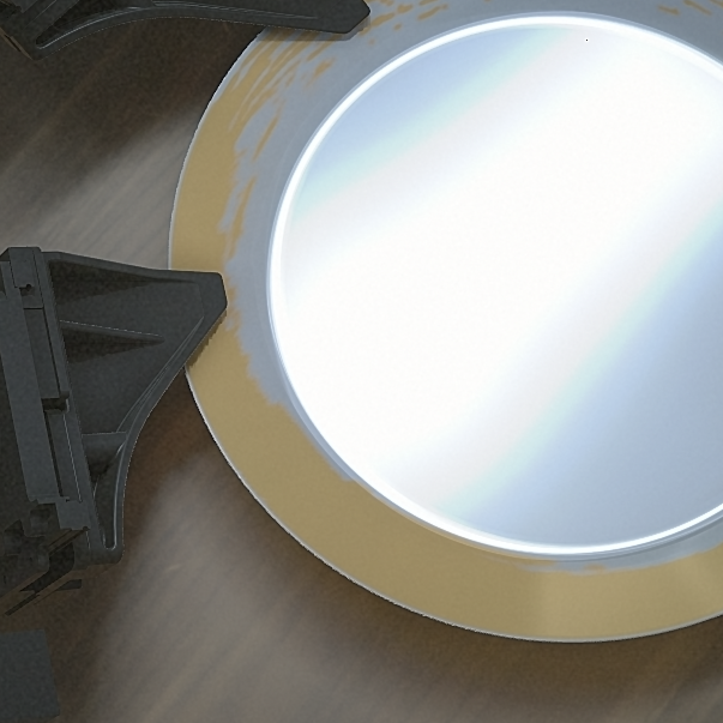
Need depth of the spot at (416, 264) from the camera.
0.895 meters.
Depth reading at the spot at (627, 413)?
0.878 meters.
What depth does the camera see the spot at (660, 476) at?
0.870 meters.
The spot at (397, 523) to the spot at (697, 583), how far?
0.098 meters.
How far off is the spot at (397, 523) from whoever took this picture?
0.862 meters.
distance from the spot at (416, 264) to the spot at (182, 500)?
0.112 meters.
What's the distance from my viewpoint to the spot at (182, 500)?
0.893 meters.
